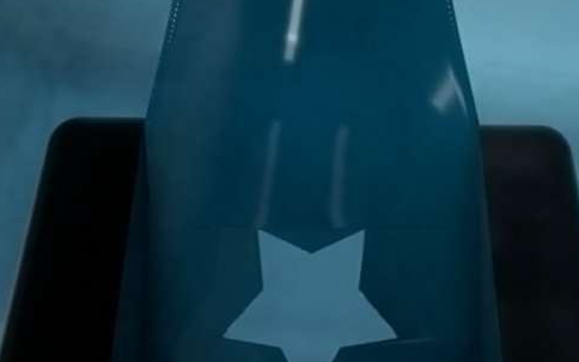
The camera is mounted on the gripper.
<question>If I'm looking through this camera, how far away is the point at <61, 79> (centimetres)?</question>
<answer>21.4 centimetres</answer>
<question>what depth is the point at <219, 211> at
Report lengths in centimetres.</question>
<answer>9.3 centimetres</answer>
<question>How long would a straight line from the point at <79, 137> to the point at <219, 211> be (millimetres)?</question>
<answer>11 millimetres</answer>
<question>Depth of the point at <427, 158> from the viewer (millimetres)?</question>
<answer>92 millimetres</answer>
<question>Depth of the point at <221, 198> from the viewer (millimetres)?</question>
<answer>93 millimetres</answer>
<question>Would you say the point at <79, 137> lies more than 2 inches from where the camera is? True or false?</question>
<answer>true</answer>
